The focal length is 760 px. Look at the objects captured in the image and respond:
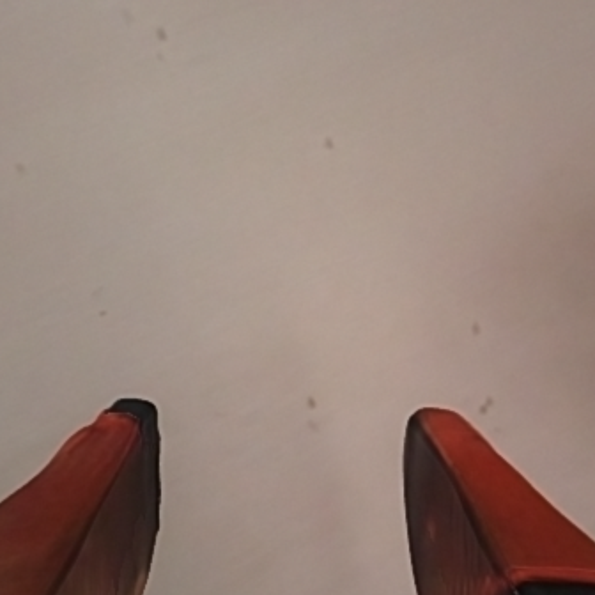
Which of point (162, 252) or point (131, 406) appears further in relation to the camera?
point (162, 252)

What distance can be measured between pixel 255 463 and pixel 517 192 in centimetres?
11.0

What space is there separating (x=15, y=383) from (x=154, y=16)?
115 mm

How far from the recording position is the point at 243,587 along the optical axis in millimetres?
201

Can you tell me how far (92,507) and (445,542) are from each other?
4.6cm

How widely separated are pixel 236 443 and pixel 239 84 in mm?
106

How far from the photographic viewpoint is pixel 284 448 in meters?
0.208

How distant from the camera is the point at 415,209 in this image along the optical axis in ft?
0.732

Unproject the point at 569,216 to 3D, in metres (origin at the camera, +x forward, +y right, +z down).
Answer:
(0.224, 0.081, -0.024)

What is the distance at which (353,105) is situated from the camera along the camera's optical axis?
229mm

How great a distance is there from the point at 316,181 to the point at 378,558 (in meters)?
0.108

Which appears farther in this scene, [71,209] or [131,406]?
[71,209]

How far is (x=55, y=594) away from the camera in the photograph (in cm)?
7.1

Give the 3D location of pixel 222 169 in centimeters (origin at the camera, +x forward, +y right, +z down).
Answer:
(22.4, -2.2, -3.7)

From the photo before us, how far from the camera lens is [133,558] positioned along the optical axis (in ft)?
0.353

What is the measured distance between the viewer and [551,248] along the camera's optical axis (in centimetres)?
22.2

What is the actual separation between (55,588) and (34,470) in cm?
14.3

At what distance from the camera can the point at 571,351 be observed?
21.6cm

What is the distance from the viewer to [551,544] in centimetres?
8.3

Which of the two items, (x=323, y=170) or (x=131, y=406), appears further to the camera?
(x=323, y=170)

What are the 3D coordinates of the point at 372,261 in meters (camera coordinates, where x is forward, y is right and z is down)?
(0.220, 0.022, -0.010)
